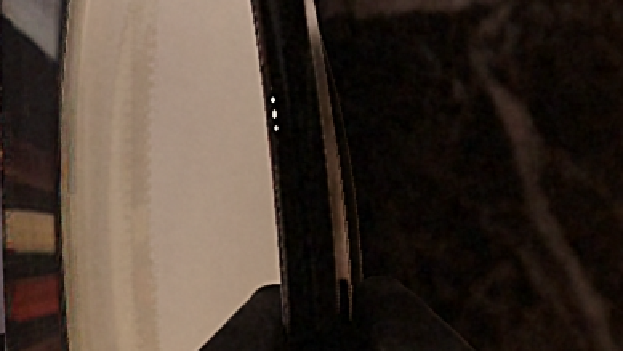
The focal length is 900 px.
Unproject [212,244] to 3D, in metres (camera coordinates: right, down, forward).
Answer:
(-0.017, 0.011, 0.152)

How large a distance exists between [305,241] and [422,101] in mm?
56

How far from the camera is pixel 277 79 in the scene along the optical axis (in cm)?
6.7

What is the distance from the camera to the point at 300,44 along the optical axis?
0.068m

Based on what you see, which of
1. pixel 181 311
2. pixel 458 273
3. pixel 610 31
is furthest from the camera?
pixel 181 311

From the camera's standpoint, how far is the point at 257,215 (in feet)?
0.437

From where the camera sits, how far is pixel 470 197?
110 mm

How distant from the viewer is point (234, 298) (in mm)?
143

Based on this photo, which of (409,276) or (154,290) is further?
(154,290)

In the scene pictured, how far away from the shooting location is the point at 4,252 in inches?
10.48

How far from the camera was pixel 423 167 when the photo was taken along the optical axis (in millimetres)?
118

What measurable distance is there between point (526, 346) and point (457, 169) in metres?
0.023

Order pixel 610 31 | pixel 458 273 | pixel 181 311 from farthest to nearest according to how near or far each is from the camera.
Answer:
pixel 181 311 > pixel 458 273 > pixel 610 31

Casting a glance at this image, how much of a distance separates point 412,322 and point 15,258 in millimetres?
216

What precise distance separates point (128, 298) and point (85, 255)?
3.3 cm

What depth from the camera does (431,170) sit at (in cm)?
11.7

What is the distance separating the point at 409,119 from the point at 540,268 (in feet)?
0.098

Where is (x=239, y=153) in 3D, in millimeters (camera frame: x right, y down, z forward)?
(-11, -3, 139)

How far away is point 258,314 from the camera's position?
7.6 centimetres

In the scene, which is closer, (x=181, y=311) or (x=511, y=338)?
(x=511, y=338)

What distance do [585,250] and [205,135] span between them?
0.077m

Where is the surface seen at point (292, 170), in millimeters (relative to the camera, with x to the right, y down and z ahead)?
(-1, 0, 66)
